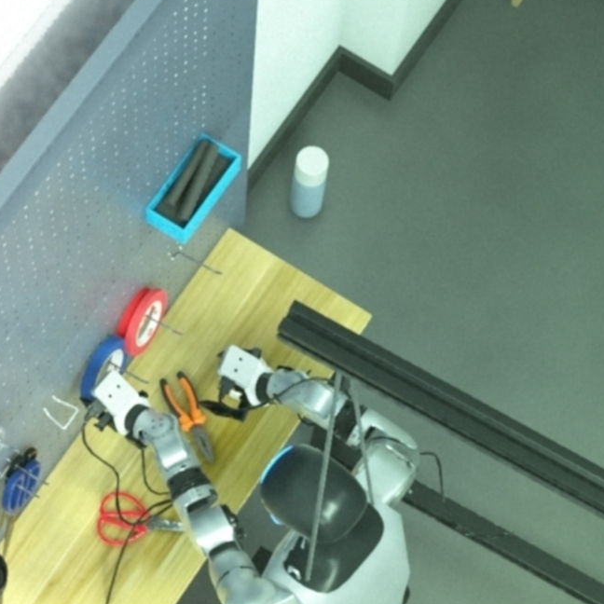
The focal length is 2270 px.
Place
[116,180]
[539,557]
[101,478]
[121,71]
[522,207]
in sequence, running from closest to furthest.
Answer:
[121,71]
[116,180]
[101,478]
[539,557]
[522,207]

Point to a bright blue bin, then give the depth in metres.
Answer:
(177,233), 3.348 metres

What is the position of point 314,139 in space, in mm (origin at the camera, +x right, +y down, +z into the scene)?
(26, -335, 4680)

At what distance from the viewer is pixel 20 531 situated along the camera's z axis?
3.651m

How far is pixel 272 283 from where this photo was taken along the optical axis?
3.845 meters

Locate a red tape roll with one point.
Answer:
(153,298)

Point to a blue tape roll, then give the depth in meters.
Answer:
(120, 354), 3.575 meters

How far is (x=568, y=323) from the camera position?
4.560 metres

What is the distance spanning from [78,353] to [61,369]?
53 mm

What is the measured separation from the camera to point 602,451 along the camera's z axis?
4462 millimetres

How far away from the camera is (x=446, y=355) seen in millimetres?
4517

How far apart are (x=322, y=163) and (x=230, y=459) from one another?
90.3cm

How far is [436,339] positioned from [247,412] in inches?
39.62

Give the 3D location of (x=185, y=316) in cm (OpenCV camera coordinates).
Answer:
(-19.7, 2.4, 381.2)

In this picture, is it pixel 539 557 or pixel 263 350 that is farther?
pixel 539 557

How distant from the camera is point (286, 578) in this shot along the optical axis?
10.472ft

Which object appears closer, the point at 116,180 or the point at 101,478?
the point at 116,180

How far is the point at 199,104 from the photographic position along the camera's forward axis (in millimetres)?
3294

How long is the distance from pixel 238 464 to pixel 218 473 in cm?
3.5

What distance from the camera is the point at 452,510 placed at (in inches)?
166.89
